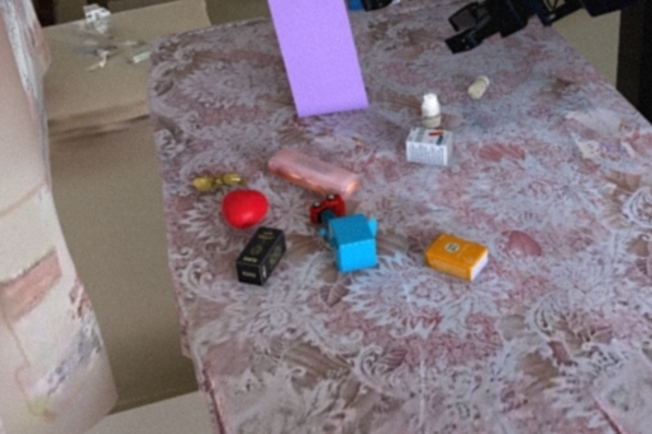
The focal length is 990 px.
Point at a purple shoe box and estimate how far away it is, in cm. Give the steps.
Position in the image: (331, 77)
Endpoints: (276, 30), (347, 14)
Size in the image = sqrt((347 - 276)^2 + (30 - 14)^2) = 73 px
True size: about 12.3 cm
Distance = focal length * true size / size in the image = 990 * 12.3 / 73 = 166.8 cm
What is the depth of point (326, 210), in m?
1.48
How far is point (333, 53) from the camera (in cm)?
169.8
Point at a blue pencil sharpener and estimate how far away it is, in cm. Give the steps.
Position in the image: (350, 253)
Endpoints: (345, 216), (355, 269)
Size in the image = sqrt((355 - 345)^2 + (269 - 216)^2) = 54 px
True size: about 7.9 cm
Distance = focal length * true size / size in the image = 990 * 7.9 / 54 = 144.8 cm
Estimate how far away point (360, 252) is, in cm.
137.6
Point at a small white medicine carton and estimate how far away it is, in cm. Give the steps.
Position in the image: (436, 142)
Endpoints: (406, 143), (453, 149)
Size in the image = sqrt((453 - 406)^2 + (149 - 143)^2) = 47 px
True size: about 7.7 cm
Distance = focal length * true size / size in the image = 990 * 7.7 / 47 = 162.2 cm
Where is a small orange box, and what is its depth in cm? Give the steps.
Position in the image: (462, 266)
Endpoints: (429, 247), (483, 265)
Size in the image = sqrt((483 - 429)^2 + (265 - 247)^2) = 57 px
True size: about 7.8 cm
Distance = focal length * true size / size in the image = 990 * 7.8 / 57 = 135.5 cm
